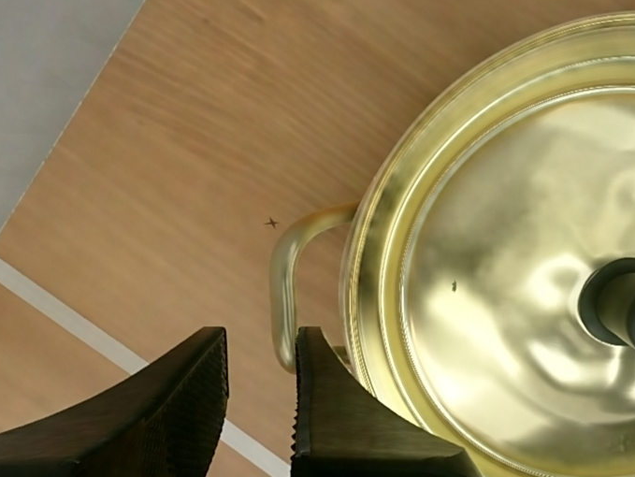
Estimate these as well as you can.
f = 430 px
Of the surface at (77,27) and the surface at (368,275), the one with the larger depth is the surface at (77,27).
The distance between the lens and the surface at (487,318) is 13.6 centimeters.
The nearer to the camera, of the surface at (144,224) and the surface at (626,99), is the surface at (626,99).
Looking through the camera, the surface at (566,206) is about 13.1 centimeters away.
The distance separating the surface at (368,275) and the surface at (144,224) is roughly 13.4 centimeters.
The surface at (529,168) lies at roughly 13.4 centimeters from the camera.
